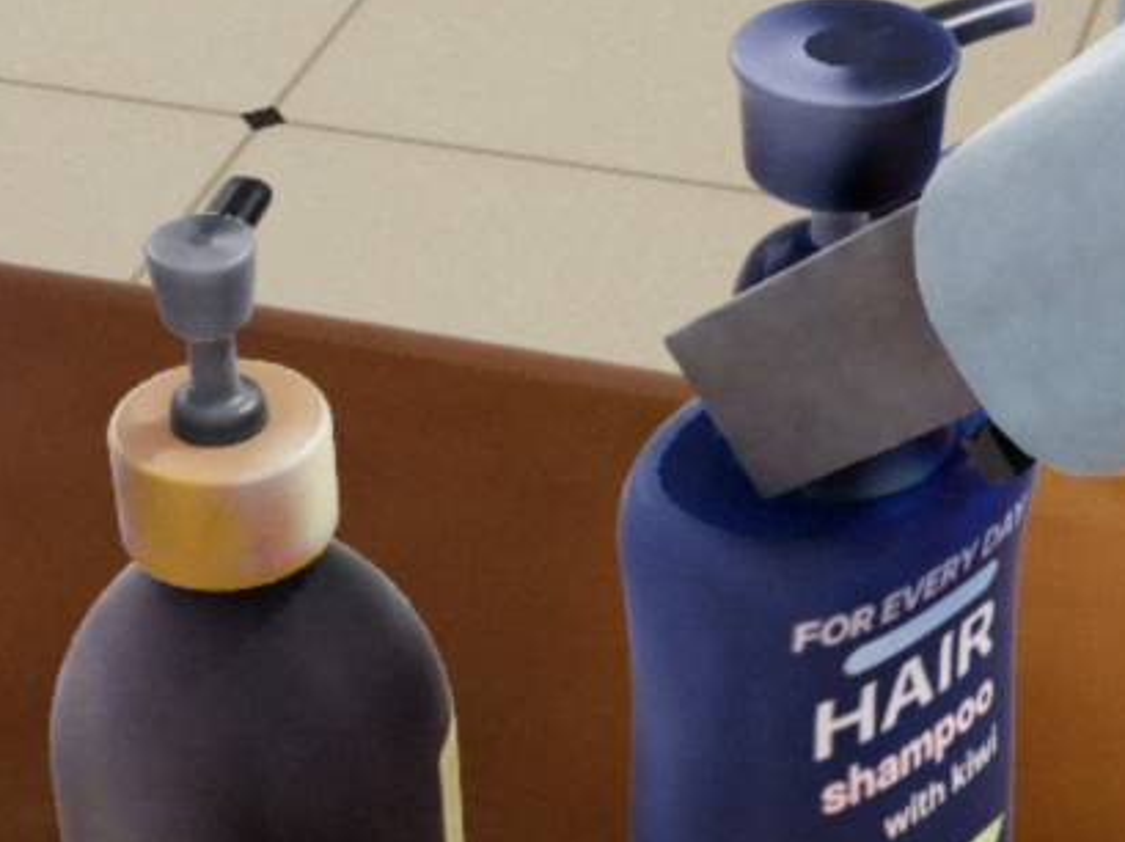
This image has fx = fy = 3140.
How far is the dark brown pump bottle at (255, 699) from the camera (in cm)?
56.2
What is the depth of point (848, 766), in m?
0.510
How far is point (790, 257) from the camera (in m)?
0.483
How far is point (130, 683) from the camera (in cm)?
55.2
